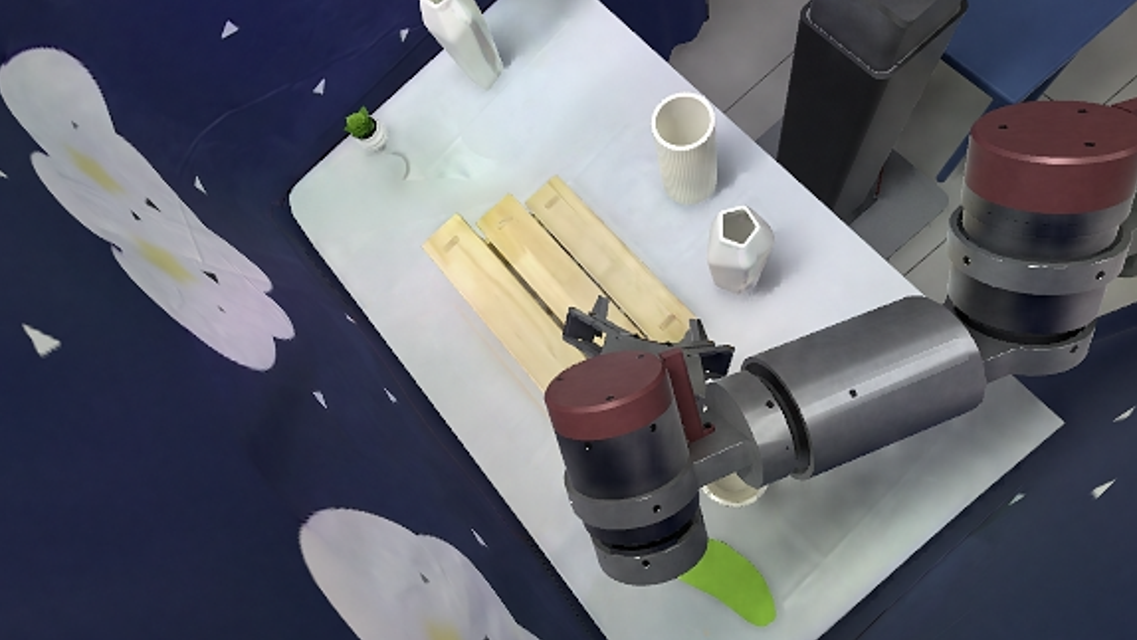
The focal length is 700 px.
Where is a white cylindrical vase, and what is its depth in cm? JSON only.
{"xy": [692, 183], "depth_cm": 93.3}
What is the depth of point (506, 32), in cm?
117.0
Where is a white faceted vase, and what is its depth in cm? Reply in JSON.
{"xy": [741, 256], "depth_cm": 78.6}
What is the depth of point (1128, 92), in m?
1.594
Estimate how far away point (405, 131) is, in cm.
117.4
